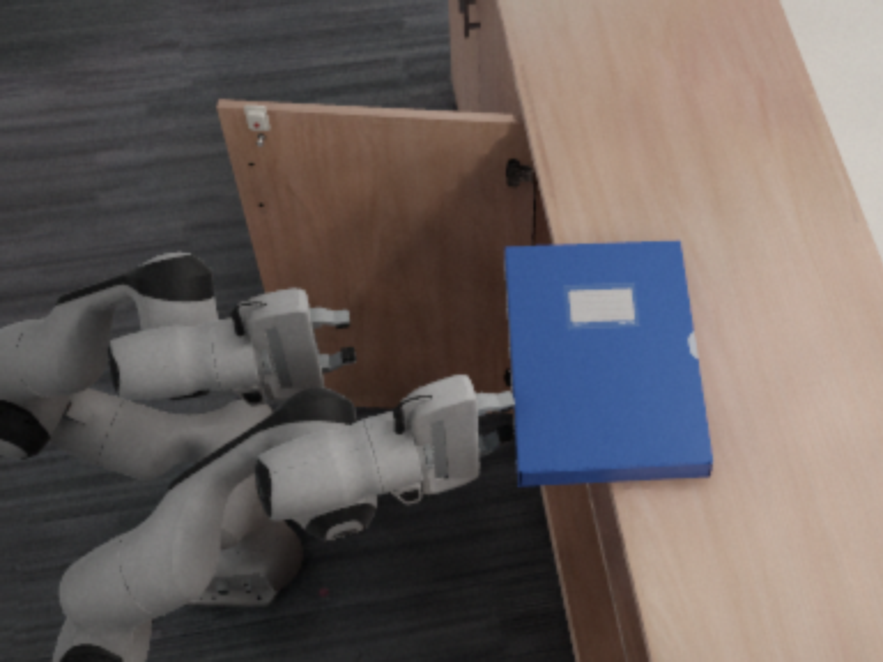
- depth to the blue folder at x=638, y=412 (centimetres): 154
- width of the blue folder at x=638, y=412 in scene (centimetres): 22
